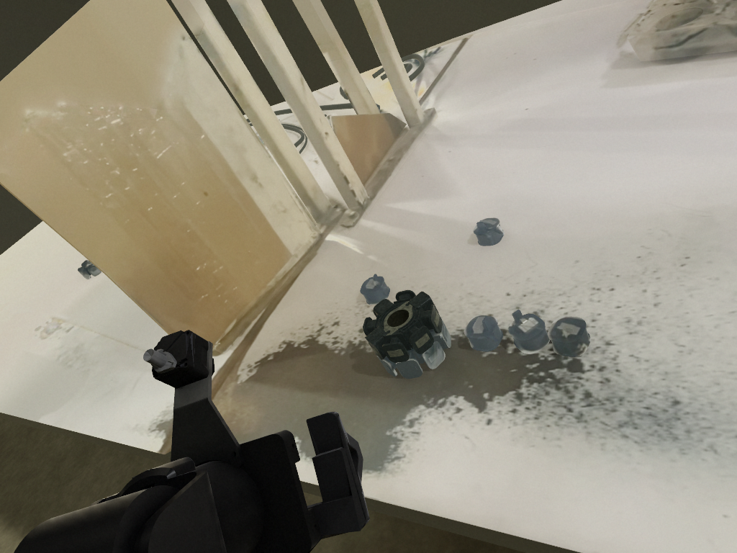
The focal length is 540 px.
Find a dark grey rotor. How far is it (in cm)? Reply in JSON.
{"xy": [383, 335], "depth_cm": 53.8}
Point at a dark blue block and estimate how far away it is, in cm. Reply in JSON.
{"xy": [569, 337], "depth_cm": 47.2}
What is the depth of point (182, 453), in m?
0.32
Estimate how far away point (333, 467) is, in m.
0.31
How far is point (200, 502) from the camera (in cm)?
24.1
